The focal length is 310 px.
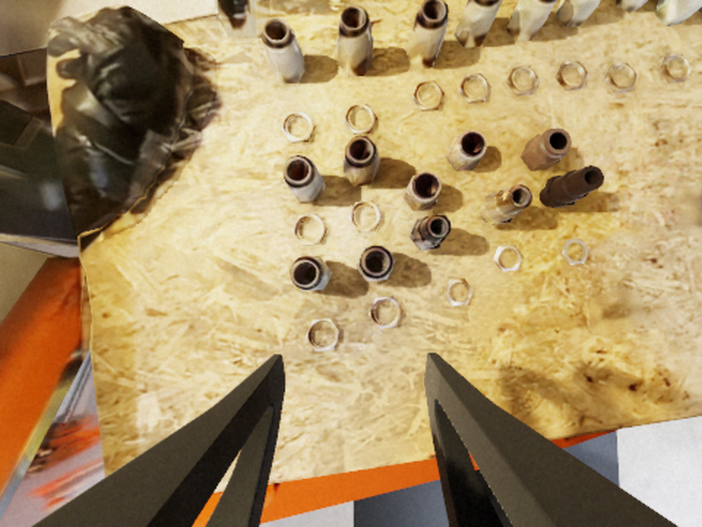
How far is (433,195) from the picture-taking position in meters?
0.237

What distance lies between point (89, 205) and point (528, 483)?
30.8 centimetres

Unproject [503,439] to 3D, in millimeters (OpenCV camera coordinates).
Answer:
(30, 34, 58)

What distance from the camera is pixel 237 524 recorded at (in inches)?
3.13

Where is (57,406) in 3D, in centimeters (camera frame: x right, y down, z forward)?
(-19.8, 9.8, 23.2)

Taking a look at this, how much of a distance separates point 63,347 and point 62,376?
21 mm

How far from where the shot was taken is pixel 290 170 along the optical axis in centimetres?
23.3

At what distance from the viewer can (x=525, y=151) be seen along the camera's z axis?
10.24 inches

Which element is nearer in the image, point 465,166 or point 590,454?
point 465,166

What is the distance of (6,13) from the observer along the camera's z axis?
28.5 cm

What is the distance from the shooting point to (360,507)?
680mm

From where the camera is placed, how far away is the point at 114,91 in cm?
22.6

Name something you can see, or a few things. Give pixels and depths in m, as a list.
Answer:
- dark brown bushing (563, 192): 0.230 m
- orange steel shelving rack (41, 354): 0.235 m

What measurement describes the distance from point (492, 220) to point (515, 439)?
216 millimetres

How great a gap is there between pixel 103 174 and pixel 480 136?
287 millimetres

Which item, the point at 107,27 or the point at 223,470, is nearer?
the point at 223,470

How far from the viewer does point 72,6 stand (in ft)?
0.932

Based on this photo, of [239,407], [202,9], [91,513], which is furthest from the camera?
[202,9]
